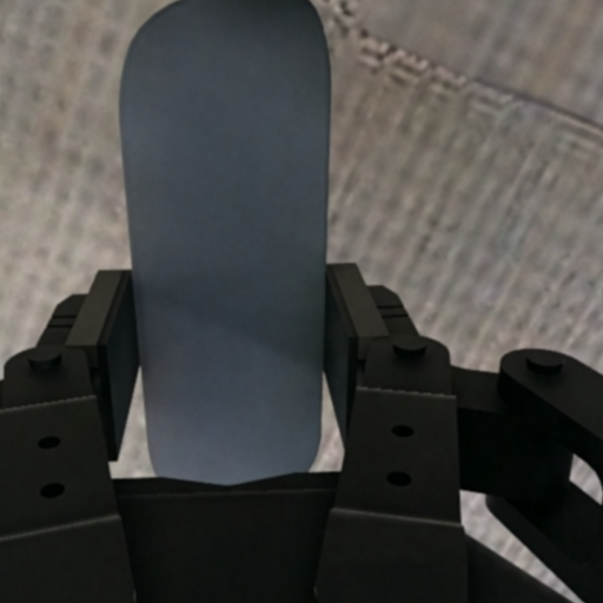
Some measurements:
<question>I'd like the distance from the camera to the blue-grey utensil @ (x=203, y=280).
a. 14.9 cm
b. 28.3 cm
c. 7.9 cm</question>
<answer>a</answer>
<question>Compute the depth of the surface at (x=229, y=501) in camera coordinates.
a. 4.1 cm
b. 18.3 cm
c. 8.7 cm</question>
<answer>c</answer>
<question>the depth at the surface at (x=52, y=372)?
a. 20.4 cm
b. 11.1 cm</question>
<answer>b</answer>
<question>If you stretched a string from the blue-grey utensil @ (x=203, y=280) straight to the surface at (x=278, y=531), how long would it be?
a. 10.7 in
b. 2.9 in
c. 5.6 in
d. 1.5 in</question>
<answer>b</answer>
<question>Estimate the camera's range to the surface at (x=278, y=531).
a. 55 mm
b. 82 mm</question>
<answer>b</answer>
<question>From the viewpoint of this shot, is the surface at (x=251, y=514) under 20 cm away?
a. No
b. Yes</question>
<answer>b</answer>
